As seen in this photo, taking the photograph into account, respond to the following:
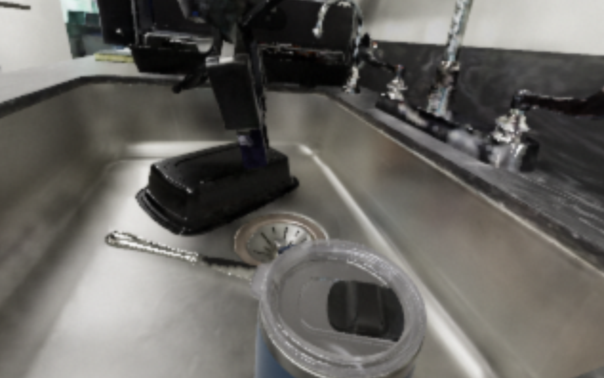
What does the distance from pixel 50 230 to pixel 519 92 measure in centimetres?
50.5

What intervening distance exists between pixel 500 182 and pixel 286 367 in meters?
0.200

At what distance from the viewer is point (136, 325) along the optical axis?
0.264 meters

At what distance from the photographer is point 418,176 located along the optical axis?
0.301 meters

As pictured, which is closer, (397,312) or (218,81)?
(397,312)

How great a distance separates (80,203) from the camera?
0.406 metres

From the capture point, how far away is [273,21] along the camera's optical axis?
50.1 centimetres

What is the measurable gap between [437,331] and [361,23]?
0.480 m

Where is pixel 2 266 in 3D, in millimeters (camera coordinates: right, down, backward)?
(-276, 65, -301)

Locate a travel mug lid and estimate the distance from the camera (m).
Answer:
[355, 310], 0.159 m

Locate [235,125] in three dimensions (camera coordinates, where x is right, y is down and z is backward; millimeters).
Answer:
(-49, -53, -219)

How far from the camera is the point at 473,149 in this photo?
0.863ft

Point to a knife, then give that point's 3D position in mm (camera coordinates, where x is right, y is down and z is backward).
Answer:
(248, 270), at (-52, 78, -322)

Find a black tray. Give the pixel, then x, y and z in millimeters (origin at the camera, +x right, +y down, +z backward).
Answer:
[170,199], at (-160, 5, -377)

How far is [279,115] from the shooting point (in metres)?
0.573

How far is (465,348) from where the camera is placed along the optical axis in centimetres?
24.8

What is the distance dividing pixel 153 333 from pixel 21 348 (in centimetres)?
8.6

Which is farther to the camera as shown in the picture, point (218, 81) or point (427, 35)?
point (427, 35)

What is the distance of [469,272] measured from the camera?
247mm
